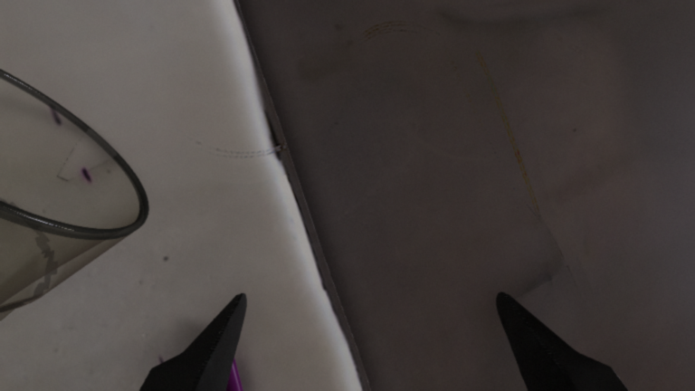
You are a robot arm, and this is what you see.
Input: What translation of the gripper, in its own frame, lands the fingertips on the point at (142,122)? A rough figure will do.
Output: 10 cm left, 4 cm up and 6 cm forward to get there.
Input: What translation of the gripper, in its own frame, lands the fingertips on the point at (375,346)? A rough figure will do.
Output: 1 cm right, 9 cm down and 4 cm forward to get there.
Input: What translation of the gripper, in its own frame, lands the fingertips on the point at (375,371)? A rough figure will do.
Output: 1 cm right, 10 cm down and 4 cm forward to get there.
